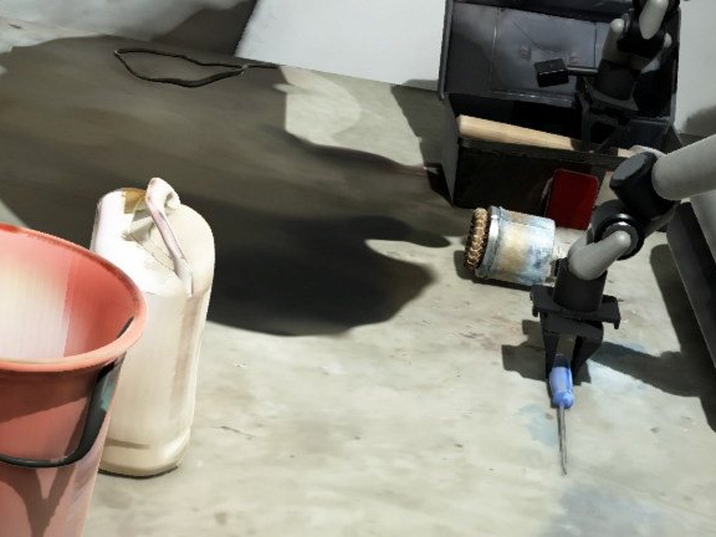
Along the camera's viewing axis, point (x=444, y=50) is twelve feet out.
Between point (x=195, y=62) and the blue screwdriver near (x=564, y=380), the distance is three feet.
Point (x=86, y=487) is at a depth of eight feet.
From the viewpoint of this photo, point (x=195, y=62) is thirteen feet away.
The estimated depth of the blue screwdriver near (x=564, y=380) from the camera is ten feet.
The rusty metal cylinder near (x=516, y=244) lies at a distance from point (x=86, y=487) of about three feet.
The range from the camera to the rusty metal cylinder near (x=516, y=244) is eleven feet.
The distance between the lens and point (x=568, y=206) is twelve feet.
